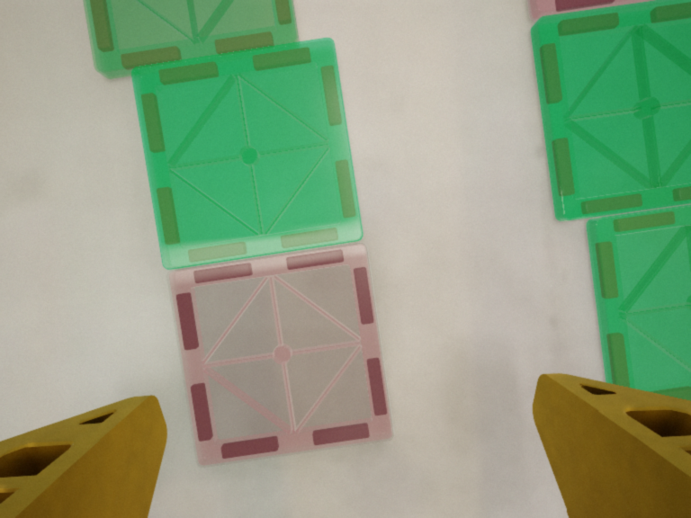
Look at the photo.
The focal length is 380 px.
Prompt: Along the viewing direction, how far away is point 147,202?
Options: 293 mm | 589 mm | 146 mm
Response: 146 mm

Prompt: How far from the pink magnetic tile near 309,371 is point 500,349?
Options: 74 mm | 142 mm
Response: 74 mm

Prompt: How distant is the green tile near 253,180 from point 59,401?
Options: 54 mm | 25 mm | 242 mm | 114 mm
Response: 114 mm

Prompt: Is it more than 70 mm from the camera to the green tile near 253,180?
Options: No | Yes
Response: Yes

Prompt: Please compute the straight-line distance between point 615,424 and point 40,129.
Options: 197 mm | 46 mm | 95 mm
Response: 197 mm

Prompt: Estimate how far from the lens the pink magnetic tile near 309,371 is.
Options: 141 mm | 232 mm
Response: 141 mm

